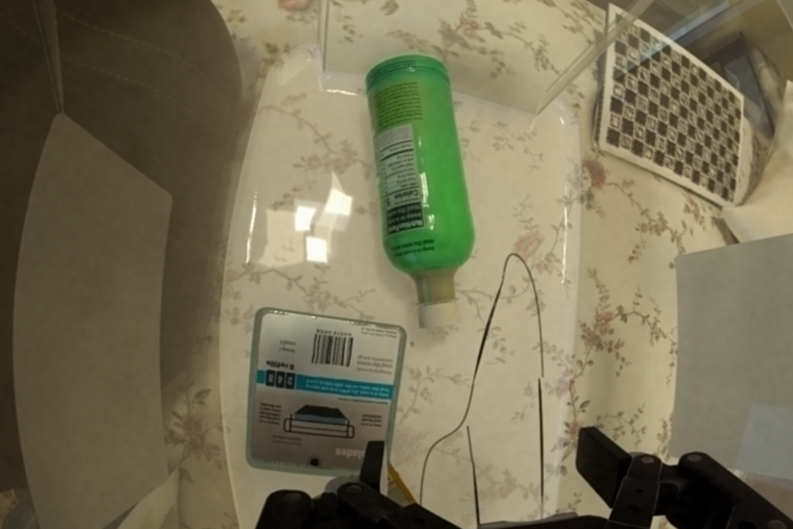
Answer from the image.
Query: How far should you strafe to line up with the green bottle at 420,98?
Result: Just about 1.0 inches to the left.
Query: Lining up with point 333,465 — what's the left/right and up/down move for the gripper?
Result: Move 3.4 inches to the left and 2.0 inches down to align with point 333,465.
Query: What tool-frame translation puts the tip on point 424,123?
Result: It needs 0.9 inches to the left, 7.1 inches up and 3.2 inches forward.
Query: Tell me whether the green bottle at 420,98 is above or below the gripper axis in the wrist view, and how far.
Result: Estimate: 7.9 inches up.
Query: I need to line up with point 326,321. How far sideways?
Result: I'd say 3.4 inches to the left.
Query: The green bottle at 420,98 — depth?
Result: About 8.9 inches from the camera.
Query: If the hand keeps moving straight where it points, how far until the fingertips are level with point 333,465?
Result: About 3.0 inches.
